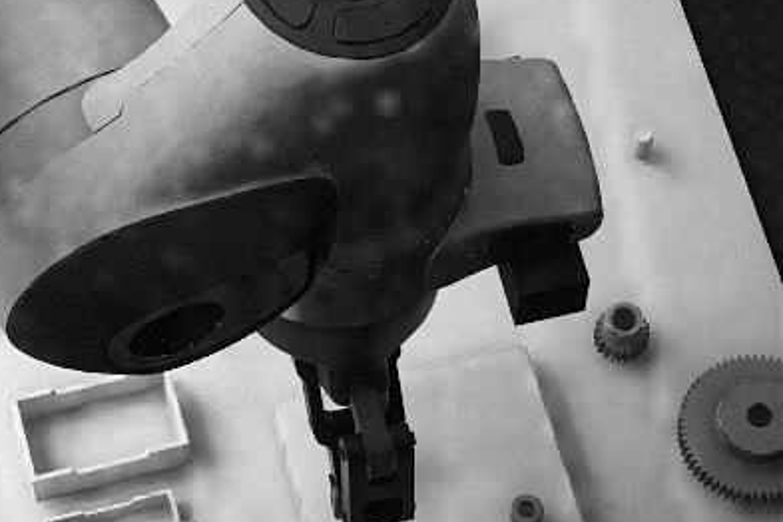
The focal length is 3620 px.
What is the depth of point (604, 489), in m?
1.460
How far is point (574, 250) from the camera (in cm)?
123.9
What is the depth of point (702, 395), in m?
1.463
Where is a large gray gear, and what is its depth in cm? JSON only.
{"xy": [704, 413], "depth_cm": 146.0}
